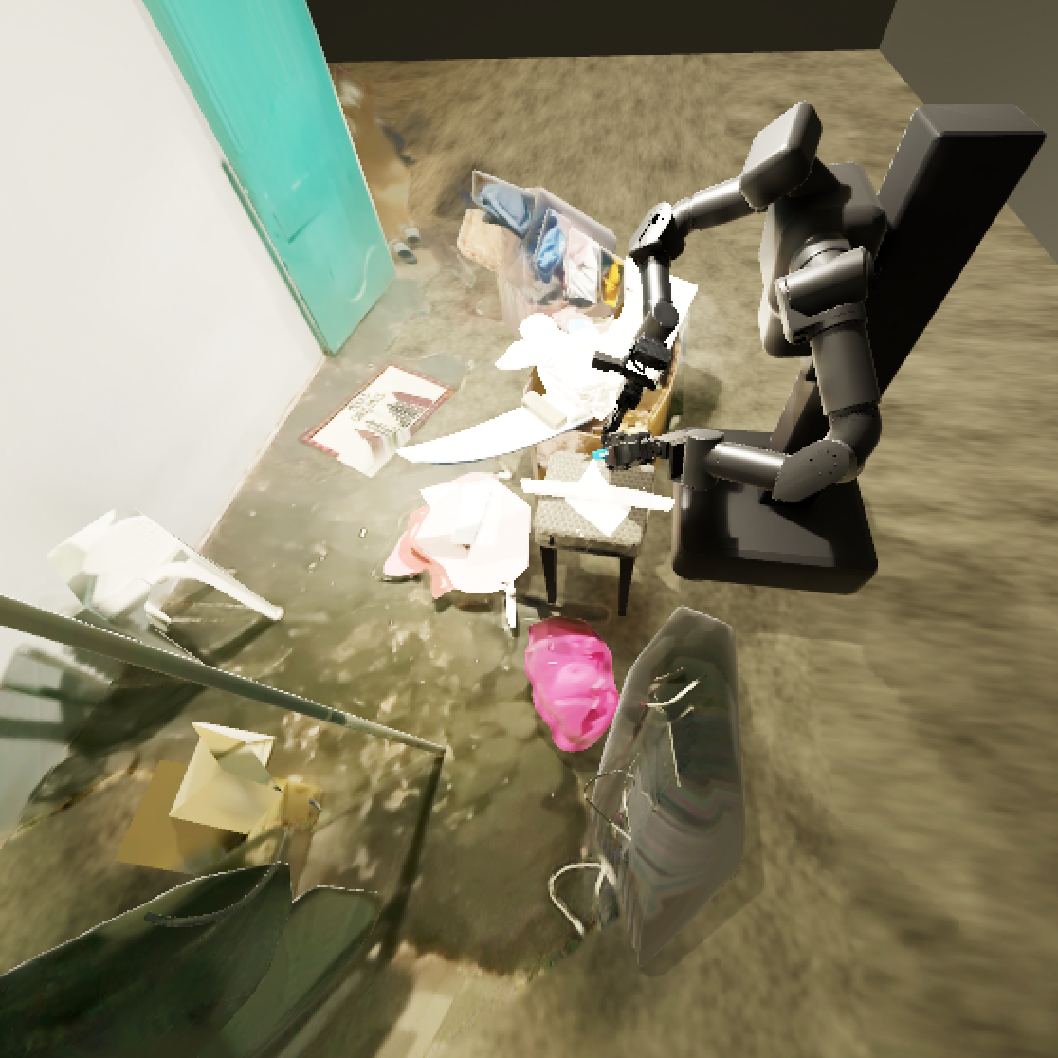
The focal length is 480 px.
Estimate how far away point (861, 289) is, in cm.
79.0
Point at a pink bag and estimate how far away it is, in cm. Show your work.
Location: (577, 694)
Endpoints: (556, 616), (590, 745)
Span in the image = √((590 − 556)² + (745 − 616)²) = 133 px
Actual span ≈ 40.5 cm
Distance = focal length × actual span / span in the image = 480 × 40.5 / 133 = 146.2 cm
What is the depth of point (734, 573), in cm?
152.4
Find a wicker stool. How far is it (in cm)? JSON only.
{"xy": [564, 526], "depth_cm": 130.5}
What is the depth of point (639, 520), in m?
1.30
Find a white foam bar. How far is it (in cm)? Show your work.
Location: (603, 493)
Endpoints: (521, 482), (674, 503)
Span in the image = √((674 − 521)² + (503 − 482)²) = 154 px
Actual span ≈ 43.0 cm
Distance = focal length × actual span / span in the image = 480 × 43.0 / 154 = 134.0 cm
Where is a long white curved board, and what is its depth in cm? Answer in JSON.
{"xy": [469, 446], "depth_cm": 148.8}
